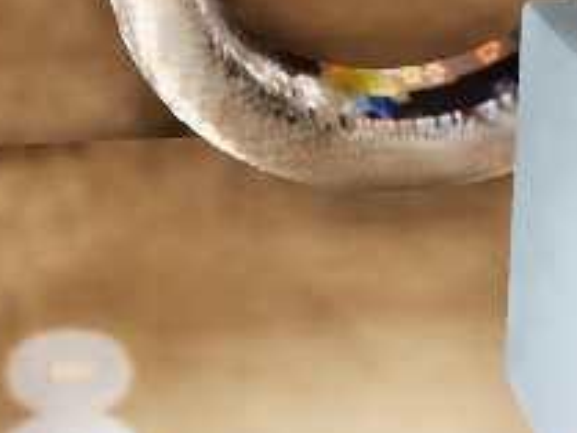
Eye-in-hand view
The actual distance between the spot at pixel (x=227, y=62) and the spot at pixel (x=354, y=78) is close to 13mm.
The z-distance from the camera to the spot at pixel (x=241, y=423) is 92mm.
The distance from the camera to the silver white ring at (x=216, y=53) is 98mm.
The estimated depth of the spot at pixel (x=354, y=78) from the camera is 108mm.
